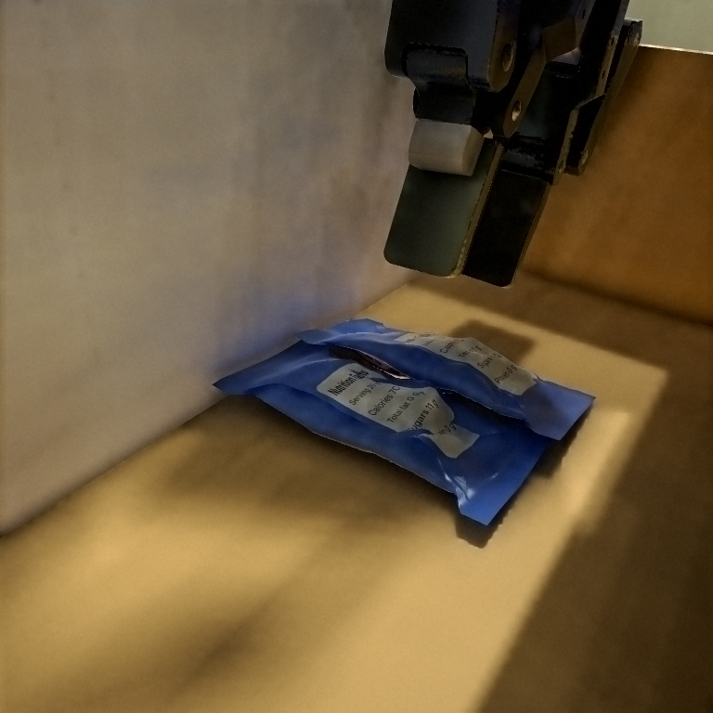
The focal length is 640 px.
1. what is distance of point column 248, row 429 to the camera
In centimeters, please. Round it.
19 centimeters
2. Camera distance of point column 645, row 418 in centimeters? Round it.
21 centimeters
3. Estimate, in the real 3D scene, the distance from point column 445, row 402 to point column 512, row 81. In centimeters, please. Round it.
9 centimeters
4. Point column 512, row 540 is less than 8 centimeters from camera, true? True or false?
false
5. I'd like the distance from the camera to point column 445, row 402. In centimeters, please. Round it.
19 centimeters
